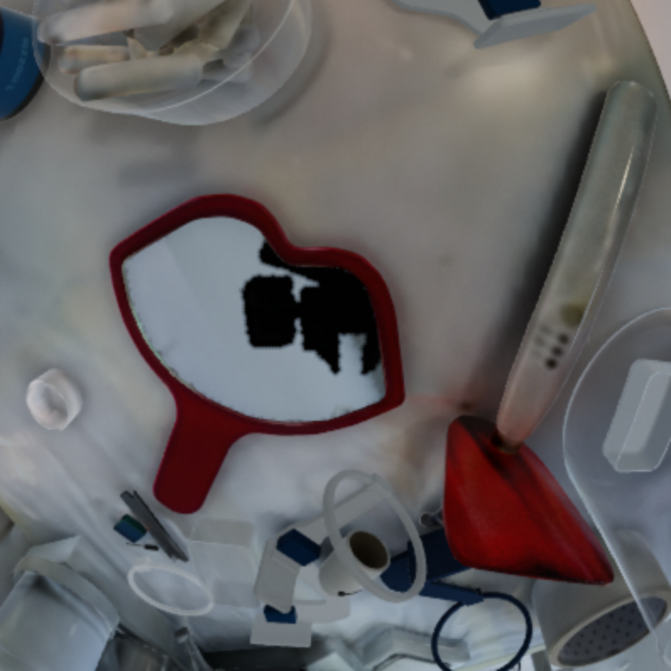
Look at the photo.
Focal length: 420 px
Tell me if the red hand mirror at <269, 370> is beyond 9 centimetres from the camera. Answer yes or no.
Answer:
yes
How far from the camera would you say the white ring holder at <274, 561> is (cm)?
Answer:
around 19.6 centimetres
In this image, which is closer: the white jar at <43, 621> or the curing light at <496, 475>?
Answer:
the curing light
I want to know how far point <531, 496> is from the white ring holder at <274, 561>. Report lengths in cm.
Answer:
around 13.6 centimetres
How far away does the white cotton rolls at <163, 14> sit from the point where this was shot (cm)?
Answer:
around 7.5 centimetres
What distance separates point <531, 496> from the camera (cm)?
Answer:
around 13.3 centimetres
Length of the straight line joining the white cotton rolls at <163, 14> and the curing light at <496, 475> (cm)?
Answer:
around 17.2 centimetres
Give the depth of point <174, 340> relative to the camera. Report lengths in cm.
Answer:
around 16.7 centimetres
